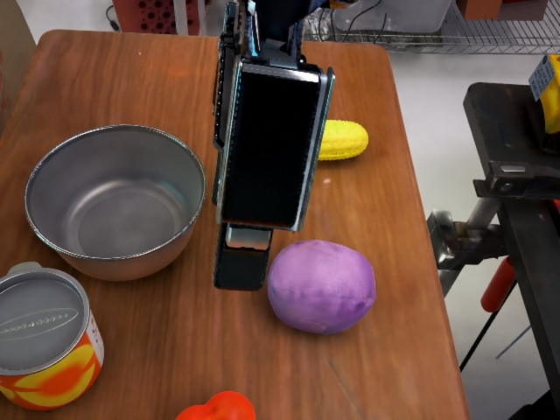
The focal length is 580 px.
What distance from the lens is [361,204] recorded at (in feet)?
1.503

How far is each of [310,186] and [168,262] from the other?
0.713 ft

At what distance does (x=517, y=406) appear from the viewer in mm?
1156

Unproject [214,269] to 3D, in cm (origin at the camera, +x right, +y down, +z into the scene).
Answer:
(-2.7, 2.5, 24.3)

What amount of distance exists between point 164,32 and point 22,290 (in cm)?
154.9

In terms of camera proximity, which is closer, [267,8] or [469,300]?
[267,8]

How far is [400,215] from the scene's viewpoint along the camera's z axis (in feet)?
1.489

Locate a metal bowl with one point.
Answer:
(116, 215)

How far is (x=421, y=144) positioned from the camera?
159.9 centimetres

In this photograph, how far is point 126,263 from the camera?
0.364 metres

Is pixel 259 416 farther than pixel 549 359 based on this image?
No

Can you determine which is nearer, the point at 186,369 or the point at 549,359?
the point at 186,369

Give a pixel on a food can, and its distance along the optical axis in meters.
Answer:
(35,395), 0.323 meters

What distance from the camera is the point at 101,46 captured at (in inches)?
21.91

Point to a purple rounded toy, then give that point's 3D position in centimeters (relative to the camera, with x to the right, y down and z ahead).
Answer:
[316,279], at (2.2, 4.2, 34.7)

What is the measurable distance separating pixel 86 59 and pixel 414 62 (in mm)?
1456

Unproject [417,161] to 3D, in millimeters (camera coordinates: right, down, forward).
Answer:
(371, -131, 1558)

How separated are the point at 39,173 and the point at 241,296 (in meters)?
0.161

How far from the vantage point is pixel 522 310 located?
4.246 ft

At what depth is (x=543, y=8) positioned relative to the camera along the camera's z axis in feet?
5.640
